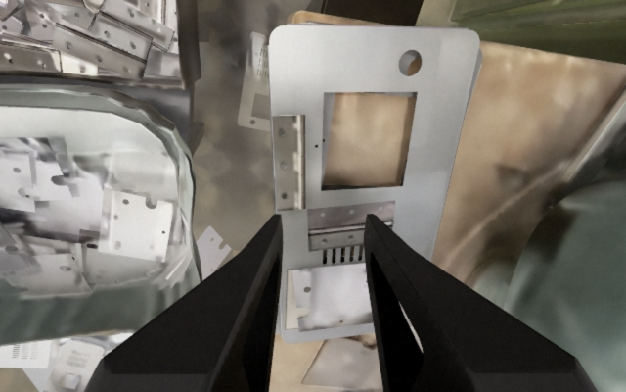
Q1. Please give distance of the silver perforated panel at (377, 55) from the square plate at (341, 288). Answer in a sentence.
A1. It's about 19.0 cm.

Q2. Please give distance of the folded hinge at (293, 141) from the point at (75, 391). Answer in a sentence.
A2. It's about 165.2 cm.

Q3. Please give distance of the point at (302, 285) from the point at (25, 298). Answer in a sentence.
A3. It's about 35.0 cm.

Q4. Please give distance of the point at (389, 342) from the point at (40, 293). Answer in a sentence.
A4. It's about 44.7 cm.

